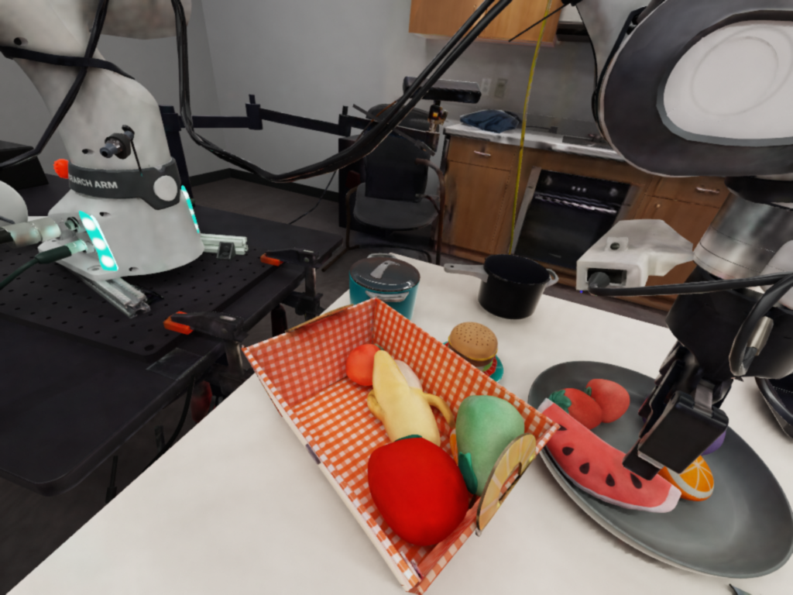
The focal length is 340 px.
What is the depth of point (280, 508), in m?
0.320
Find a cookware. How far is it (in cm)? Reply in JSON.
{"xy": [382, 278], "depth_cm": 52.2}
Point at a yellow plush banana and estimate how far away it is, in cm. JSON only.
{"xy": [403, 398], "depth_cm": 35.8}
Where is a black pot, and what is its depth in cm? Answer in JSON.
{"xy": [520, 287], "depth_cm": 57.0}
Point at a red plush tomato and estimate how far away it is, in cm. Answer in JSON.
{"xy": [427, 501], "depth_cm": 26.1}
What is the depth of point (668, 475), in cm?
34.7
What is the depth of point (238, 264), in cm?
59.2
